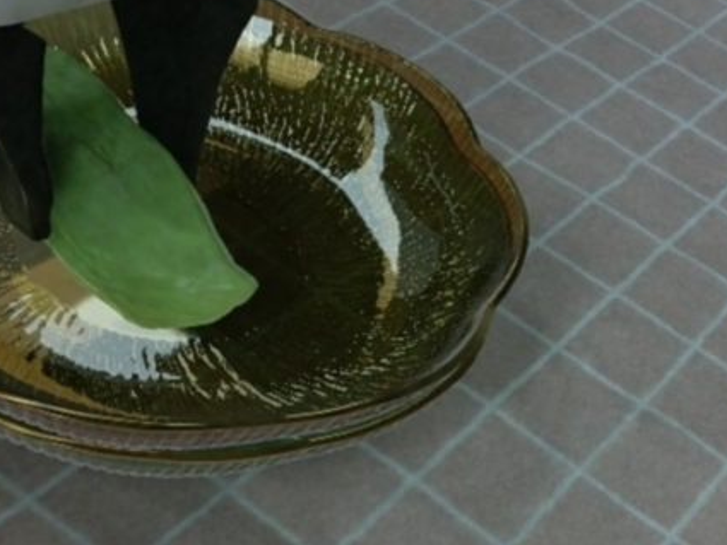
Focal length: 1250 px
Q1. Tell me which of point (x=168, y=65) and point (x=585, y=64) is more distant from the lens.
A1. Point (x=585, y=64).

Q2. So how far is point (x=315, y=14) from the green cucumber at (x=146, y=243)?
A2. Approximately 28.5 cm.

Q3. Which object, point (x=462, y=385) or the green cucumber at (x=146, y=243), has more distance to the camera?
A3. Point (x=462, y=385).

Q4. Find the distance between point (x=514, y=344) and point (x=462, y=385).
A4. Approximately 3.5 cm.

